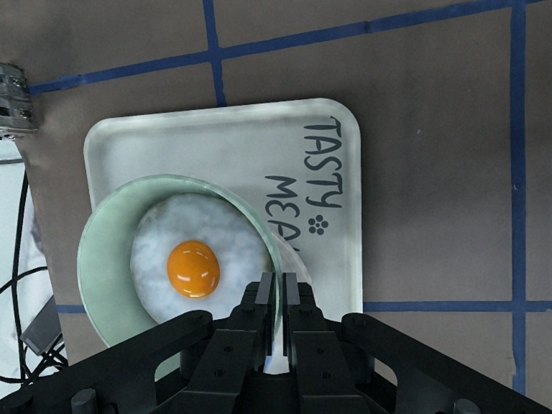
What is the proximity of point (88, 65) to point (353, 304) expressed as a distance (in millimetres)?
346

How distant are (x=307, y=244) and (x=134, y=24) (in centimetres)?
26.4

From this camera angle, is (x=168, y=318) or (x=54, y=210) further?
(x=54, y=210)

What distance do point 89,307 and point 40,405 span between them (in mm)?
121

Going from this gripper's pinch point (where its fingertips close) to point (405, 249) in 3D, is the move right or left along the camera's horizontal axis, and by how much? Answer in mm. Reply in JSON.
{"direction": "right", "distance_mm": 113}

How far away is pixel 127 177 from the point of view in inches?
12.15

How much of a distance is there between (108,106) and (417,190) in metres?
0.31

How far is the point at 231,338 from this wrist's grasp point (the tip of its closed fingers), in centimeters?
6.5

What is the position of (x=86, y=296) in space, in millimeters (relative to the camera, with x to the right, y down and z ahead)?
(-109, 52, 174)

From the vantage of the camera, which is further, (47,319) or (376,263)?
(47,319)

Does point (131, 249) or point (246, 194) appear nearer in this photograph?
point (131, 249)

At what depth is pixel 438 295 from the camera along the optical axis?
267 mm

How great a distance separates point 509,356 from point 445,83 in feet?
0.79

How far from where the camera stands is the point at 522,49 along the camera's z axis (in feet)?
0.74

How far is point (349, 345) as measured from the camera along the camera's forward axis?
9.9 centimetres

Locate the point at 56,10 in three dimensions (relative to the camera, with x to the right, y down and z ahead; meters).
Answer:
(-0.218, -0.195, 0.300)

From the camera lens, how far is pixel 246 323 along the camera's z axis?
0.10m

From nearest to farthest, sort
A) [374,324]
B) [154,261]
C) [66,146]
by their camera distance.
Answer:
[374,324], [154,261], [66,146]

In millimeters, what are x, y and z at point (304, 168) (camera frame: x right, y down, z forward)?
(25, -34, 270)

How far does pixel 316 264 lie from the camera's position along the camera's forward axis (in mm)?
282

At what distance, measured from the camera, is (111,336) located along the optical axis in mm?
178

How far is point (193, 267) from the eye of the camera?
172 millimetres

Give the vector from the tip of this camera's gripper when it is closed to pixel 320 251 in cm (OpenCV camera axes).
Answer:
(3.9, -0.2, 13.2)

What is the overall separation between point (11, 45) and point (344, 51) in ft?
1.13

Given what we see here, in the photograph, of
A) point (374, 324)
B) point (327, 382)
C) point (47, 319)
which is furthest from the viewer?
point (47, 319)

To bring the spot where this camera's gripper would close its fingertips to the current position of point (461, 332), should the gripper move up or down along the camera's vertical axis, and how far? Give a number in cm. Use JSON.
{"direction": "down", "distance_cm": 6.8}

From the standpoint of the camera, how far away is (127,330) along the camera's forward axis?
0.19 m
